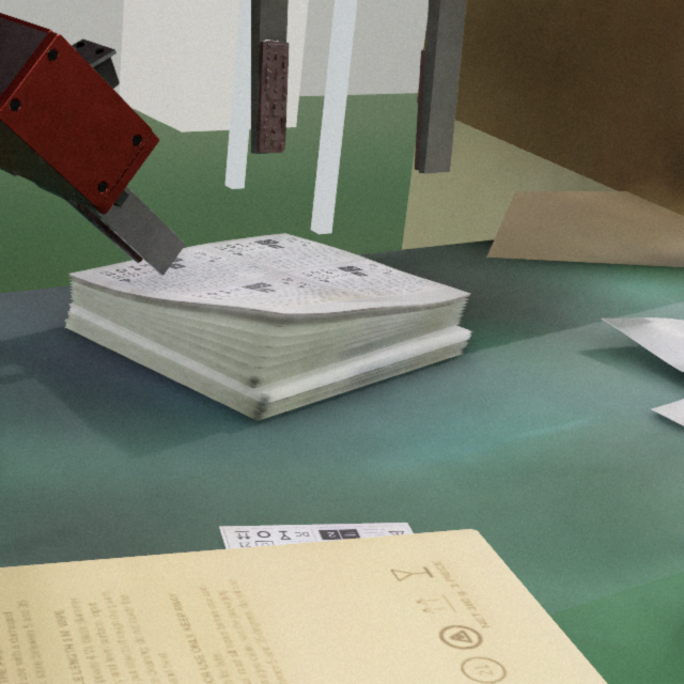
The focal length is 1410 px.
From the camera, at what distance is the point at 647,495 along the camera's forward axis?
658mm

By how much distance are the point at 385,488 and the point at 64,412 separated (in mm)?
161

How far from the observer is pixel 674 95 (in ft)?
3.77

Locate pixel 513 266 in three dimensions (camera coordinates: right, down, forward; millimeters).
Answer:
(119, -52, 977)

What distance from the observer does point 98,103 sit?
590 millimetres

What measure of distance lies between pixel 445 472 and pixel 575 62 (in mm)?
694

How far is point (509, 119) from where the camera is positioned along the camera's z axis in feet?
4.43

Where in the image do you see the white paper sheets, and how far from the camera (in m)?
[662,338], 0.825 m

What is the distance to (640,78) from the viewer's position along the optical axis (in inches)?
46.57

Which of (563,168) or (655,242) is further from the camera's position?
(563,168)

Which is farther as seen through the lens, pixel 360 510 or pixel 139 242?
pixel 139 242

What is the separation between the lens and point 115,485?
61.0 cm

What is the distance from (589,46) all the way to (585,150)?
3.56 inches

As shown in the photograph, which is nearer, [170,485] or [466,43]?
[170,485]

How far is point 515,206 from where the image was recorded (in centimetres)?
111.9

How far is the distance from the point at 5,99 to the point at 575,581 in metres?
0.30

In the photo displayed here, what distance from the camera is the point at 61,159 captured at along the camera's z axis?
586mm

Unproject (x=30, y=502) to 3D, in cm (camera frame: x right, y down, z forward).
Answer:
(-13.0, 6.7, 58.7)
